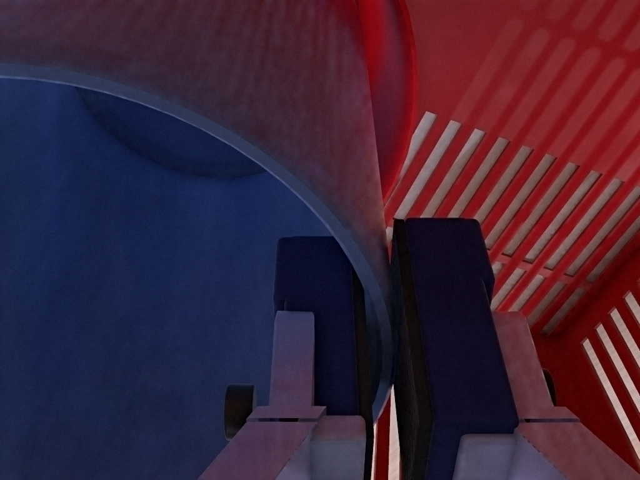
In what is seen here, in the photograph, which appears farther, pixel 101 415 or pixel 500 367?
pixel 101 415

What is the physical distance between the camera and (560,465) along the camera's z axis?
0.243 ft

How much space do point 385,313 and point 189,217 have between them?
0.340 ft

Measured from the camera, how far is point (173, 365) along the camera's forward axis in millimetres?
154

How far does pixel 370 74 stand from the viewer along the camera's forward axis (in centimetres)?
18.0

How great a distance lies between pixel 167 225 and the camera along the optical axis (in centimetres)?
18.5

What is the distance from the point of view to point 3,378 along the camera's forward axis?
139mm

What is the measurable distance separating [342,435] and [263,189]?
0.397ft

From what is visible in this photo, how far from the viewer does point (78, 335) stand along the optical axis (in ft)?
0.50

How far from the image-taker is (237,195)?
195mm

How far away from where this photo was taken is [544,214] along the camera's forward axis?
0.23 m

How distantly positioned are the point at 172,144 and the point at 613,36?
119 mm

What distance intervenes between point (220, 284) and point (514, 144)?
9.6 cm

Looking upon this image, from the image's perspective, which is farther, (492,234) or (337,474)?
(492,234)

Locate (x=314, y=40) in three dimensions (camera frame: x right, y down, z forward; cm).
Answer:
(-0.1, -3.2, 11.6)

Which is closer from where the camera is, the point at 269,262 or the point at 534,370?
the point at 534,370

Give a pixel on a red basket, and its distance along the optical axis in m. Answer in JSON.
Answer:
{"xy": [586, 50], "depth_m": 0.192}

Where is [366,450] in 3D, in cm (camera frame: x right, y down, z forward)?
(0.5, 2.4, 8.3)
